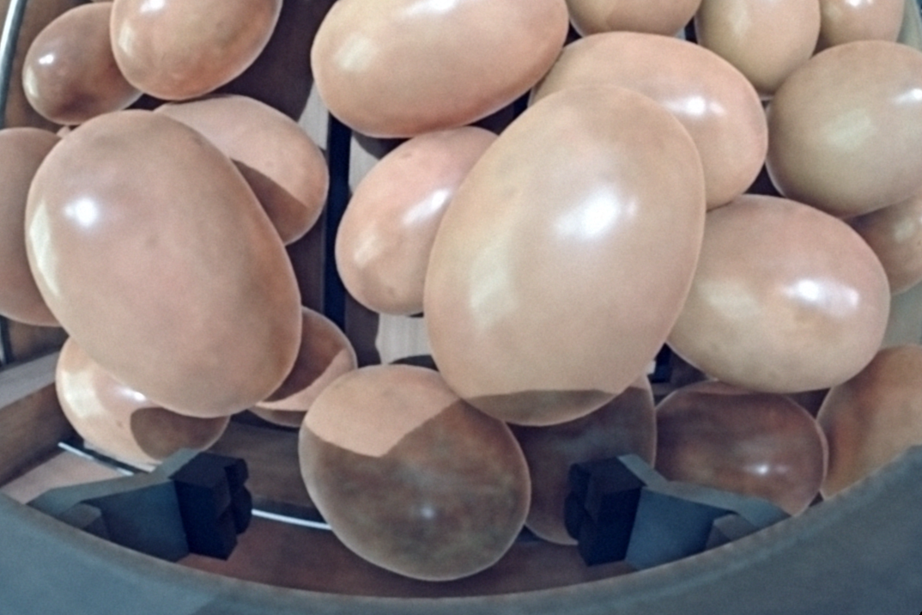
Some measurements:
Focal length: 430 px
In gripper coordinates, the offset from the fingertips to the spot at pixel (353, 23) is 1.5 cm to the left, 11.5 cm up and 2.1 cm forward.
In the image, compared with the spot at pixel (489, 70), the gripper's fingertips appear lower.
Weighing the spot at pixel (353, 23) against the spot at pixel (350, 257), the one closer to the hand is the spot at pixel (350, 257).
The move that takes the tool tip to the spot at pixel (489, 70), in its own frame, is 2.2 cm to the right, 10.1 cm up and 2.2 cm forward.
